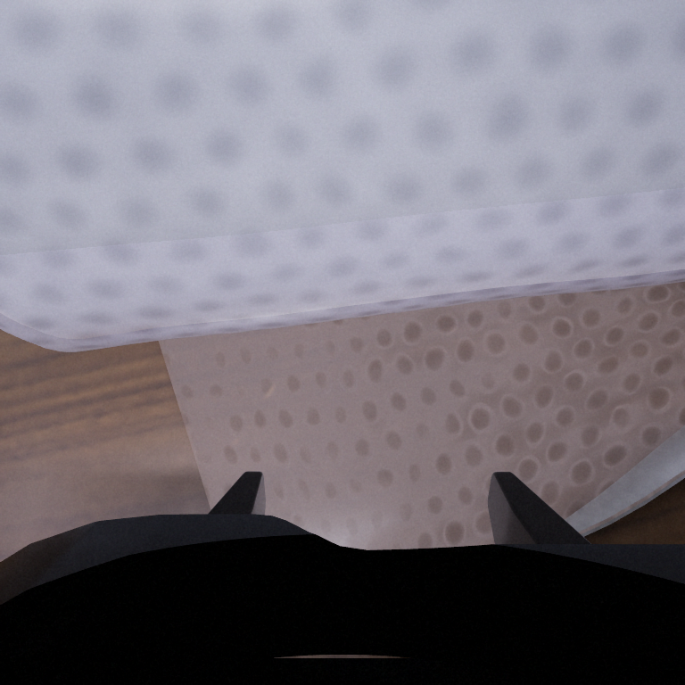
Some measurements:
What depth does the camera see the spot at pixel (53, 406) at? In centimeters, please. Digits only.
17.7
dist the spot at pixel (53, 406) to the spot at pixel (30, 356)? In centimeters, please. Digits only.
1.9
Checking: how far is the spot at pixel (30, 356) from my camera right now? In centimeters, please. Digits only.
18.0
